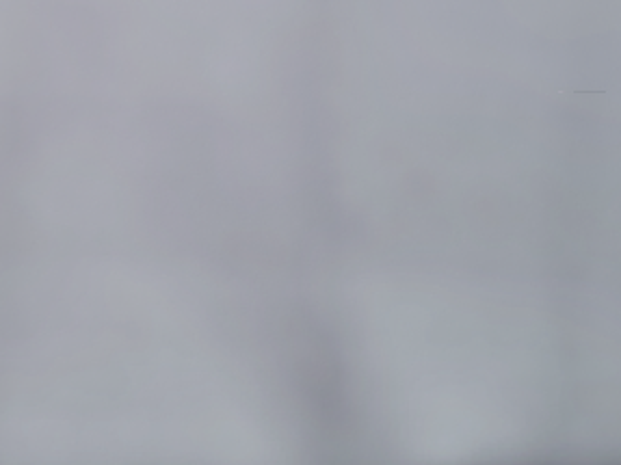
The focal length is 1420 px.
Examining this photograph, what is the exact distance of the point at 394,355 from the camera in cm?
17.4

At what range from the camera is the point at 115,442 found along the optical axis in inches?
6.87

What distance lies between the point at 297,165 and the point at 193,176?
1.3 cm

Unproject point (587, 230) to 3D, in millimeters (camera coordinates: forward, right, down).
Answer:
(174, 34, 0)

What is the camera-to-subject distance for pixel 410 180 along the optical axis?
17.6 centimetres

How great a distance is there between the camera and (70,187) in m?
0.179

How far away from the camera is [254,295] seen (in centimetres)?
17.6

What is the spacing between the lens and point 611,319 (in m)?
0.173

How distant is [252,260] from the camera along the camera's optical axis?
176 mm

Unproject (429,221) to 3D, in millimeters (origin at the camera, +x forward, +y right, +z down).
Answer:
(176, 15, -1)

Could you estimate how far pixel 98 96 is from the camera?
18.0 cm

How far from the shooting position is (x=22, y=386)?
176mm

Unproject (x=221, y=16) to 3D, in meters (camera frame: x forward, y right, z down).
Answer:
(0.180, -0.011, -0.027)
